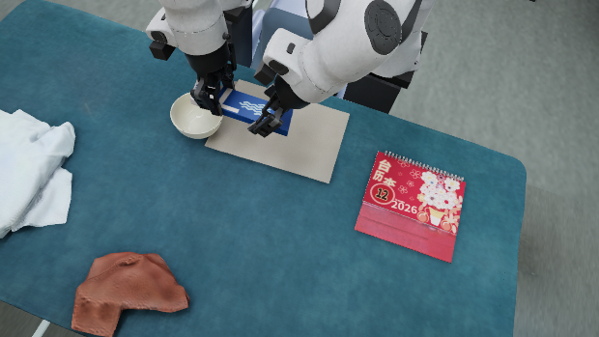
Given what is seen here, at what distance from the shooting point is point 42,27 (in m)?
1.052

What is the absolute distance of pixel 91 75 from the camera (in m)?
0.998

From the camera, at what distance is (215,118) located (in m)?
0.961

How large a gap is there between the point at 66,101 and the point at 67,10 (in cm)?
30.9

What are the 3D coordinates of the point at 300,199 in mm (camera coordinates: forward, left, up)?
(906, -3, -69)

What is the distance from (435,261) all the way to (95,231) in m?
0.710

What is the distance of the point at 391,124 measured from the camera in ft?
3.380

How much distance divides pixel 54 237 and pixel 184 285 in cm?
27.9

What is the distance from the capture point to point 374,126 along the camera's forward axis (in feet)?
3.346

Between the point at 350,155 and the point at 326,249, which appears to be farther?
the point at 350,155

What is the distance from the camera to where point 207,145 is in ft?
3.072

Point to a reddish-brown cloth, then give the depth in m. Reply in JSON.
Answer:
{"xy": [98, 300], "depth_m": 0.726}

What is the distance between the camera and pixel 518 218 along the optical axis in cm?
94.4

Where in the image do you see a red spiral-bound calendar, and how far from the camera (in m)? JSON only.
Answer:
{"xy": [389, 210], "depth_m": 0.912}

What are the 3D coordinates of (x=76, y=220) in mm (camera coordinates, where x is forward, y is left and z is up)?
(829, 455, -107)

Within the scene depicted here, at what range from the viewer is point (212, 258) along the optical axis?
2.702ft

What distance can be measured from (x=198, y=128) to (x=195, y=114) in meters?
0.040

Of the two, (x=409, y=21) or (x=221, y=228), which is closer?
(x=409, y=21)

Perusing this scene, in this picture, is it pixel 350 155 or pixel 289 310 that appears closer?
pixel 289 310
